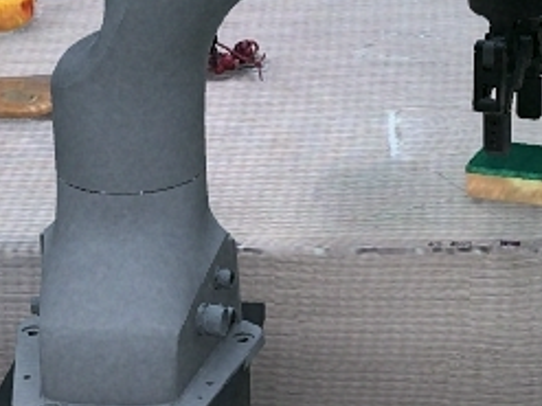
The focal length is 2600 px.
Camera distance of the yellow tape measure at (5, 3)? 2.64 m.
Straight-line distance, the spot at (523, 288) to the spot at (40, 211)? 0.41 m.
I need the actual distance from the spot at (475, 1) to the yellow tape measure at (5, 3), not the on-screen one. 0.67 m.
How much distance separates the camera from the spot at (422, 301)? 2.14 m.
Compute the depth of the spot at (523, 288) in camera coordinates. 2.13 m.
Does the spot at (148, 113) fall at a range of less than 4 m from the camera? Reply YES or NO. YES.
